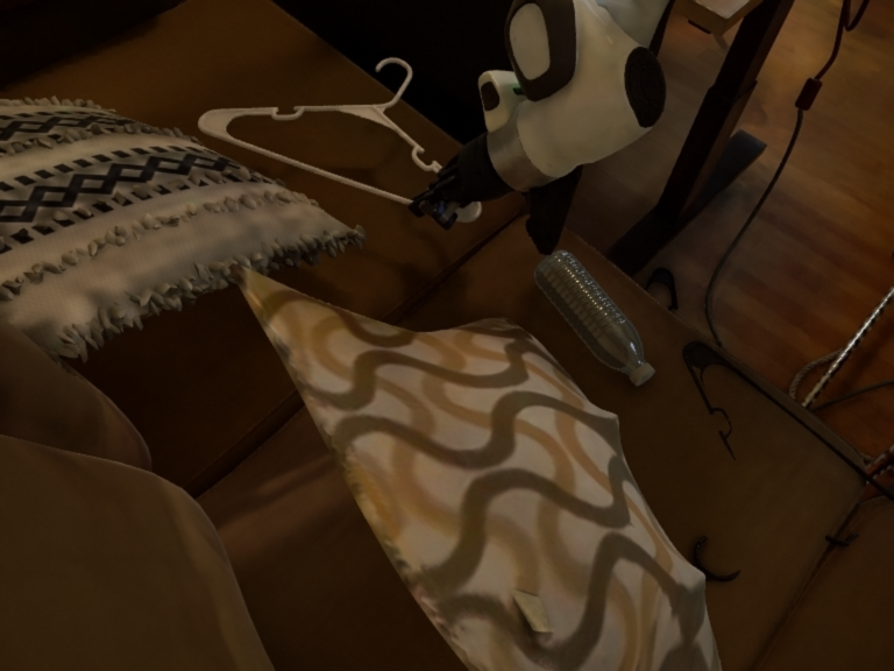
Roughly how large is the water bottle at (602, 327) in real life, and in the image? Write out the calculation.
Actual size ≈ 20.2 cm
Opposite edges: (544, 257), (647, 380)
Size in pixels = √((647 - 544)² + (380 - 257)²) = 160 px
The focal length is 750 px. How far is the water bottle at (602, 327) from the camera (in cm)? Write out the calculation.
Distance = focal length · actual size / size in pixels = 750 · 20.2 / 160 = 94.7 cm
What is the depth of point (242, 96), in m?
1.143
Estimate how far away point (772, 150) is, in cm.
181.7
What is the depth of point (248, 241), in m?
0.784
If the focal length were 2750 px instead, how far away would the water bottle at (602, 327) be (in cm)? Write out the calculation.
Distance = focal length · actual size / size in pixels = 2750 · 20.2 / 160 = 347.2 cm
